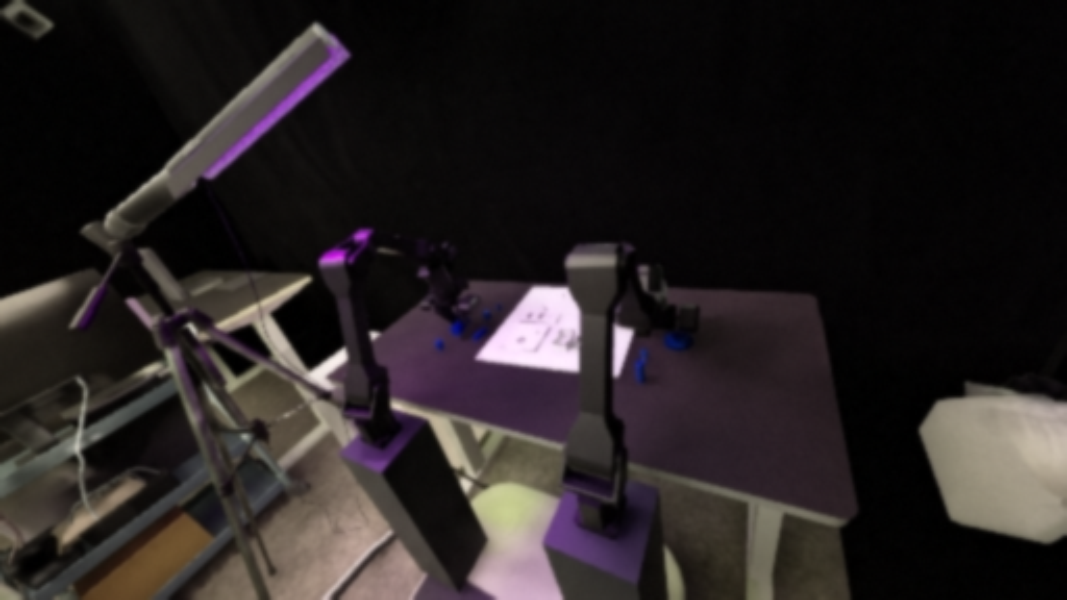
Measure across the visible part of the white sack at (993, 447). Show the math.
Physical size ≈ 34.4 cm
Edge pixels: (993, 395), (993, 531)
Size in the image = 531 − 395 = 136 px
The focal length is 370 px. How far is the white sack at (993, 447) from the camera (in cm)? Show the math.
Depth = focal length × physical size ÷ size in the image = 370 × 34.4 ÷ 136 = 93.6 cm
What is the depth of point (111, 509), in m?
1.245
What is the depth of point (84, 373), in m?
1.160
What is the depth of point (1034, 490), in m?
0.857
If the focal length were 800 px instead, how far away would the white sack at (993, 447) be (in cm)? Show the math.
Depth = focal length × physical size ÷ size in the image = 800 × 34.4 ÷ 136 = 202.4 cm
